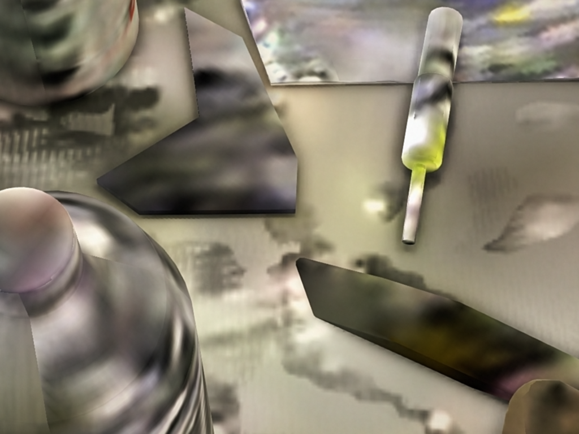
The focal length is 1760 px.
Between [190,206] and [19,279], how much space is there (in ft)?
0.961

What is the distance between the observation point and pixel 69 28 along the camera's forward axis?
0.750m

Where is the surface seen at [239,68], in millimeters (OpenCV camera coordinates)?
(-23, -68, 809)

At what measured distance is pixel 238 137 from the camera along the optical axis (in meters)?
0.793

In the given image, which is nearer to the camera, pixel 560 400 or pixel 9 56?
pixel 560 400

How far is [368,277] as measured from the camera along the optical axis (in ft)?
2.504

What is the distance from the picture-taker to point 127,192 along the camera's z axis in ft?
2.561

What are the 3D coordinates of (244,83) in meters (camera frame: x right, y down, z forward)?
(-0.021, -0.061, 0.805)

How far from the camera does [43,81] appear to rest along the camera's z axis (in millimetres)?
783

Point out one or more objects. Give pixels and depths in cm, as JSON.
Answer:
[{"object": "dark angular slab", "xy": [415, 334], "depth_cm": 75.2}, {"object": "screwdriver", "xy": [440, 40], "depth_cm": 80.3}, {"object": "dark grey angular plate", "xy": [257, 161], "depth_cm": 78.8}]

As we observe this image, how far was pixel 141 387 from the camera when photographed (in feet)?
1.780

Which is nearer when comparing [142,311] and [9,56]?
[142,311]

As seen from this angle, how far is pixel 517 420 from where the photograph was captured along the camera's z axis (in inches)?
27.95

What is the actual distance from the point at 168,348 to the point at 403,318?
22.2 cm

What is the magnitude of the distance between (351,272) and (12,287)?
298 millimetres

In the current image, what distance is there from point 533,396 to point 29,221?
280mm

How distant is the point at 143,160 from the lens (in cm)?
78.7

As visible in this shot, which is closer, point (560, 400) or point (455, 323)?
point (560, 400)
